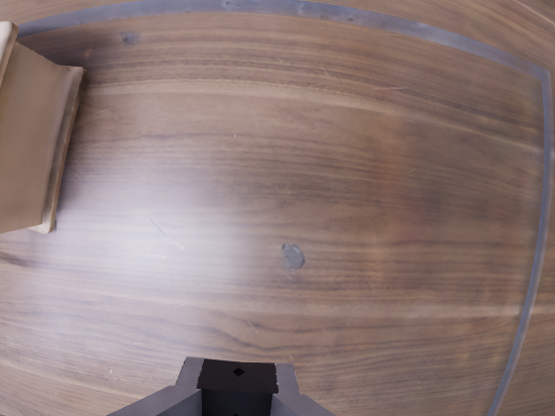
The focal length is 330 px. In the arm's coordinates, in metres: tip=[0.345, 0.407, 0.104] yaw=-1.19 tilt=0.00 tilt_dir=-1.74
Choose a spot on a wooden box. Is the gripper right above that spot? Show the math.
Wooden box: pixel (23, 100)
Where the gripper would land: (248, 253)
Error right in the picture: about -0.164 m
Error up in the picture: about 0.111 m
Picture right, in the arm's axes = (cos(yaw), sin(yaw)) = (cos(-1.19), sin(-1.19)) = (0.372, -0.928)
Picture up, in the arm's axes = (-sin(yaw), cos(yaw)) = (0.928, 0.372)
Move = error right * picture right + error up * picture up = -0.164 * (0.372, -0.928) + 0.111 * (0.928, 0.372) = (0.042, 0.193) m
Target = tip + move = (0.345, 0.407) + (0.042, 0.193) = (0.387, 0.600) m
Length of the move = sqrt(0.042^2 + 0.193^2) = 0.198 m
Lined up (within 0.02 m)? 0.198 >= 0.02, so no
